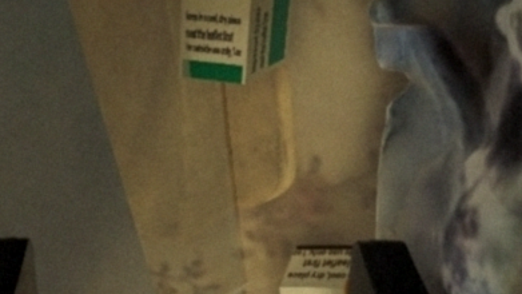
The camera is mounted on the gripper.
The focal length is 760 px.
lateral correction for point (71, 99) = left
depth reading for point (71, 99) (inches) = 7.3
